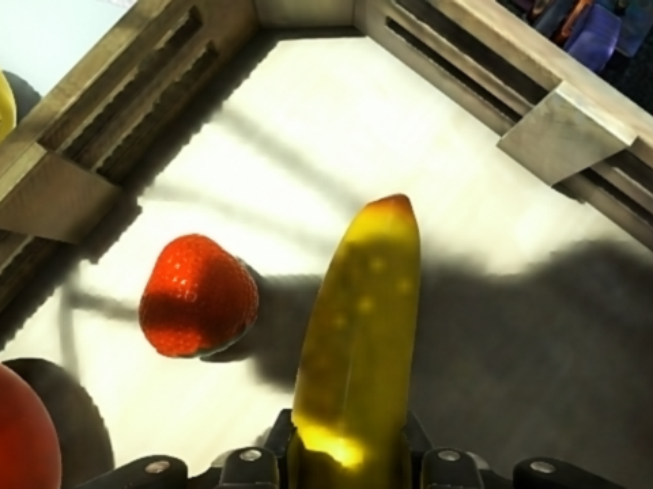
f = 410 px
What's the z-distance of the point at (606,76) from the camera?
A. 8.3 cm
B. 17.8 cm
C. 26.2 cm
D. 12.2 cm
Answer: C
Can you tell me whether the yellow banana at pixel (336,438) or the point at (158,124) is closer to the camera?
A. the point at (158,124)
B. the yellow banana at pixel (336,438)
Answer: B
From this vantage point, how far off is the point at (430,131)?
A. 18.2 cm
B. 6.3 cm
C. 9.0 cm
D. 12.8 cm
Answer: A
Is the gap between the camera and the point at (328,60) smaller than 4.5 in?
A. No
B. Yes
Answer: A
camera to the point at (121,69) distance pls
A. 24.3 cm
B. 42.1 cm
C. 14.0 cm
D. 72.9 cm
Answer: C
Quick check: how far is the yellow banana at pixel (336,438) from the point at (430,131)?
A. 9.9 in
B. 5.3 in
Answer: B
